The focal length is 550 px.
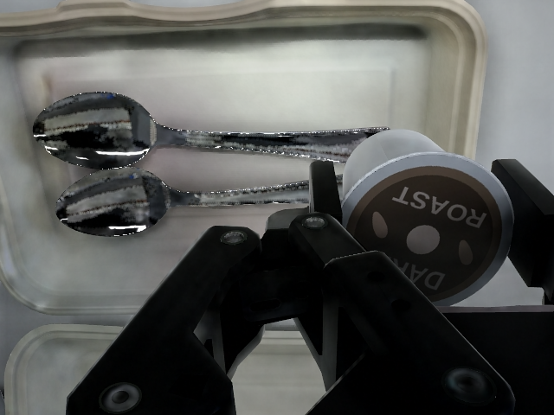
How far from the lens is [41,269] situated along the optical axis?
11.31 inches

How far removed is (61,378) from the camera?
1.041ft

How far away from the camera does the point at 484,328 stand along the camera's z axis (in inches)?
3.82

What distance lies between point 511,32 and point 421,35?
40 millimetres

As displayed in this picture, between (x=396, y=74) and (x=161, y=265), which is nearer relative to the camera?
(x=396, y=74)

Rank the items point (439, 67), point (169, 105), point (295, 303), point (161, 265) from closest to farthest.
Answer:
point (295, 303), point (439, 67), point (169, 105), point (161, 265)

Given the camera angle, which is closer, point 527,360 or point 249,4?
point 527,360

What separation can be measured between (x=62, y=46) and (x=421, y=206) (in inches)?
7.42

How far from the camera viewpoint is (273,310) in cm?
12.6

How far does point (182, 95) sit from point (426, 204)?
14.9 cm

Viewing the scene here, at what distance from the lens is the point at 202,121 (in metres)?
0.27

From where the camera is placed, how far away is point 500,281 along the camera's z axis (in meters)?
0.30

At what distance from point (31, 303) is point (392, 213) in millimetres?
207

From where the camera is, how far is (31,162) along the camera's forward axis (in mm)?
276

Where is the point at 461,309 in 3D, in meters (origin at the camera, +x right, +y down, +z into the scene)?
(0.034, 0.019, 0.103)

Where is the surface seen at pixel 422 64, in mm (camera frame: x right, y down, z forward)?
(66, -65, 251)

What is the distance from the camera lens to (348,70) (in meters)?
0.25
